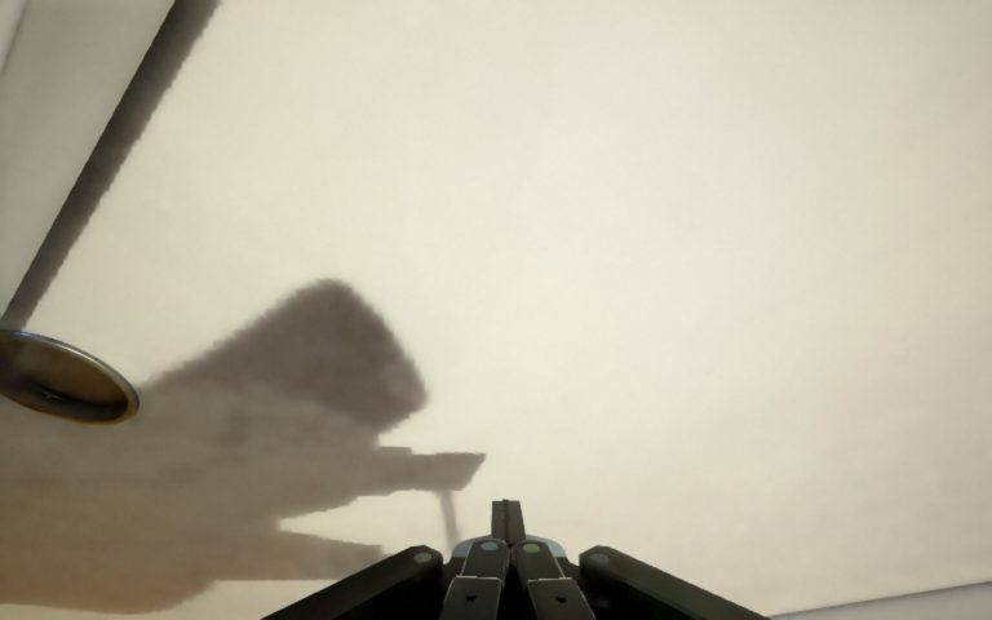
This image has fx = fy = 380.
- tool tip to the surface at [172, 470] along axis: 6.5 cm
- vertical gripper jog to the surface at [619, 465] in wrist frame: Up by 0.6 cm
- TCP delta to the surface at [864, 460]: Right by 19.8 cm / up by 1.0 cm / forward by 5.4 cm
